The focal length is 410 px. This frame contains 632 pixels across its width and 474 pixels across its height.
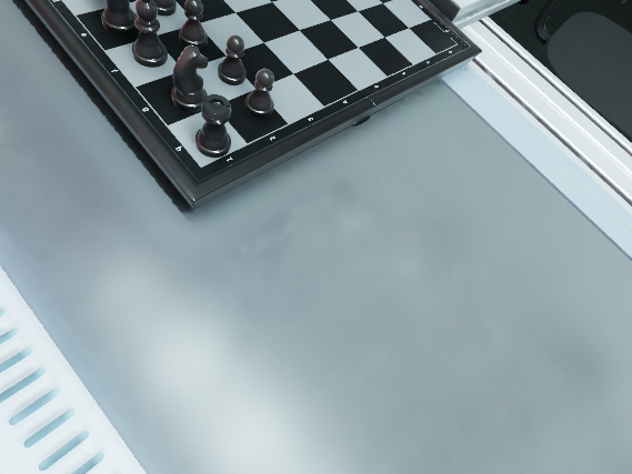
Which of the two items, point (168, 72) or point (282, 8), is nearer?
point (168, 72)

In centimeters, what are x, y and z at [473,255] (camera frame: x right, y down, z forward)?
(10.5, 1.3, 27.5)

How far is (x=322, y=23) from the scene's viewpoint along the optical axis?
311mm

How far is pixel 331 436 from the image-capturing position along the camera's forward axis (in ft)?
0.644

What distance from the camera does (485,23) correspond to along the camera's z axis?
0.424 meters

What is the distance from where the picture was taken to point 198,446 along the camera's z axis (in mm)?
178

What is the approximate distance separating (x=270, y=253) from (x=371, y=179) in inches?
3.68

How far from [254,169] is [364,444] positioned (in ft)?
0.507

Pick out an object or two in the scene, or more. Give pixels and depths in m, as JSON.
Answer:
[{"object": "black rook", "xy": [212, 143], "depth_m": 0.221}, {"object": "black knight", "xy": [188, 86], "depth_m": 0.226}, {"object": "black bishop", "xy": [157, 57], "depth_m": 0.242}, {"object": "black pawn", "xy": [198, 34], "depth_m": 0.256}, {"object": "black king", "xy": [122, 16], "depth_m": 0.244}]

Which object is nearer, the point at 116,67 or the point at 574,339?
the point at 116,67

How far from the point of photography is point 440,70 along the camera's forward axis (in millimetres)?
325

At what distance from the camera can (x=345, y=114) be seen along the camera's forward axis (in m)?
0.270

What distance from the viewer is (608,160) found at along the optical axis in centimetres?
37.1

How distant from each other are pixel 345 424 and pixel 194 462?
0.072 metres

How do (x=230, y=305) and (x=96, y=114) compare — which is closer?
(x=230, y=305)

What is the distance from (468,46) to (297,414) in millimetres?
326

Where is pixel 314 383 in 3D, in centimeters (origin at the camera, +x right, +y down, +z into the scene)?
(-0.1, 7.4, 20.6)

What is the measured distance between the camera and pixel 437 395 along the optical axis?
0.222 metres
